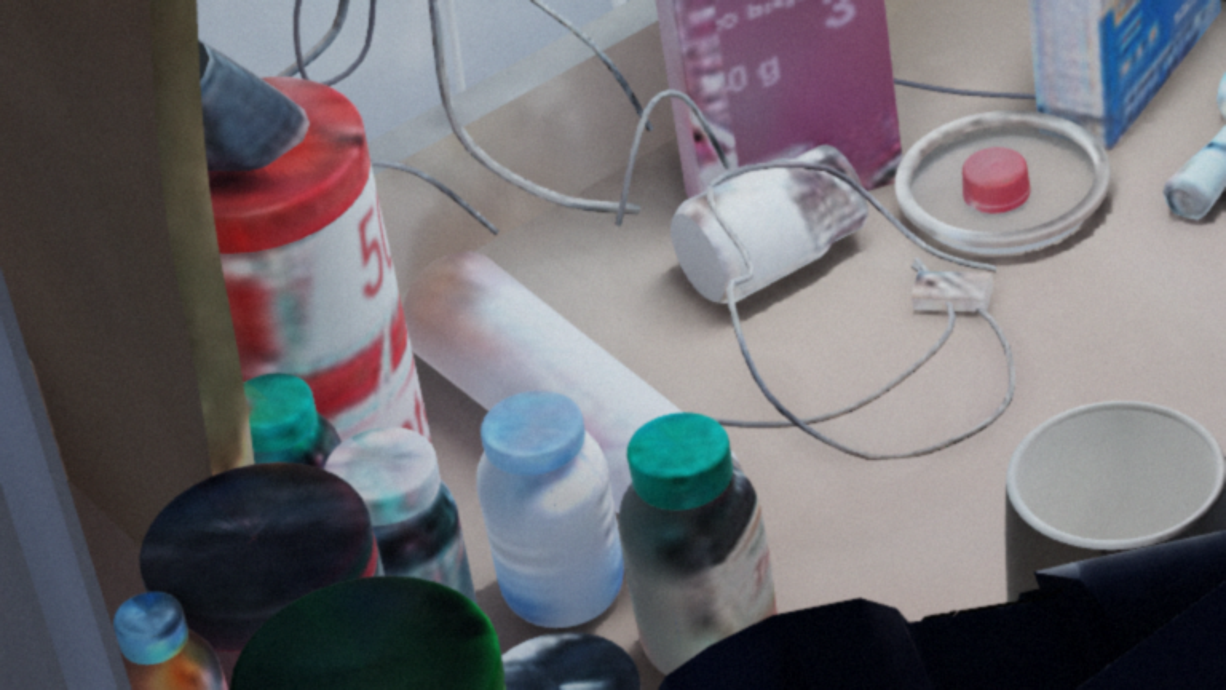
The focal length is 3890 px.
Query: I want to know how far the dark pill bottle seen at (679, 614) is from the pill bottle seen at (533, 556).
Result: 7 cm
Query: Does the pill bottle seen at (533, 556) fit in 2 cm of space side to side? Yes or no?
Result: no
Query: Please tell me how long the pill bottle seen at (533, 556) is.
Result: 10 cm
